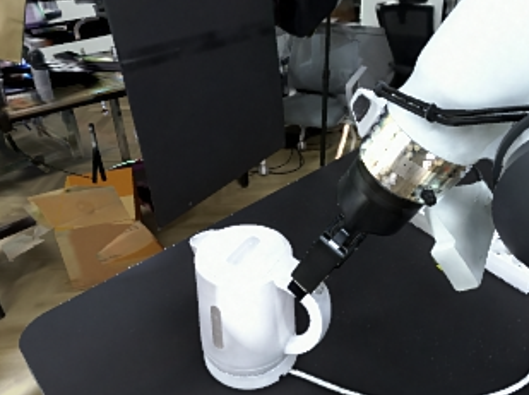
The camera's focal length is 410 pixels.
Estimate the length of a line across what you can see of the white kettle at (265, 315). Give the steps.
Physical size ≈ 18.8 cm
Edges: (255, 225), (271, 369)
Size in pixels = √((271 - 255)² + (369 - 225)²) = 145 px
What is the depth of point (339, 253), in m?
0.358
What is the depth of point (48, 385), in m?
0.559
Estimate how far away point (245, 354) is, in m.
0.520
